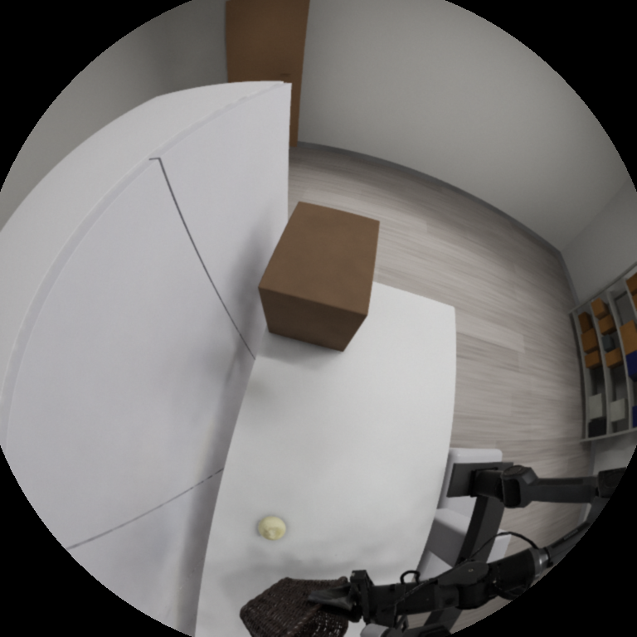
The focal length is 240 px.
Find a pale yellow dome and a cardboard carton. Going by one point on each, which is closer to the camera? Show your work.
Pale yellow dome: at (278, 527), depth ≈ 37.5 cm
Cardboard carton: at (336, 272), depth ≈ 43.4 cm
Comparison: 37.5 < 43.4
Closer to the camera: pale yellow dome
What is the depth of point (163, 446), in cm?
29.1
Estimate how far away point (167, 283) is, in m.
0.251
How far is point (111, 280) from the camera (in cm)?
15.8
